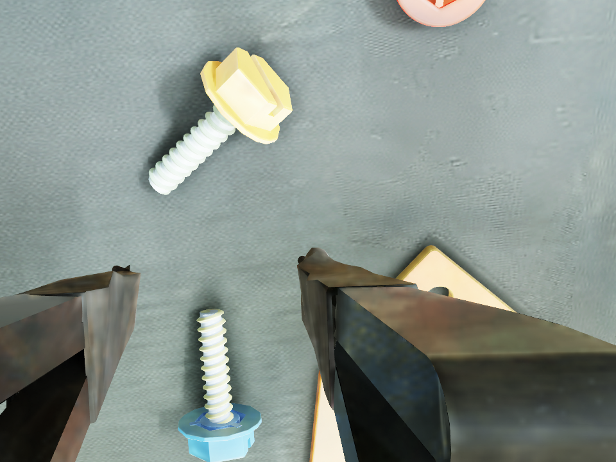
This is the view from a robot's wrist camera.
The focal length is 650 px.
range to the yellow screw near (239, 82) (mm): 200
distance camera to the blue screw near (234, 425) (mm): 255
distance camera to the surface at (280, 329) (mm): 270
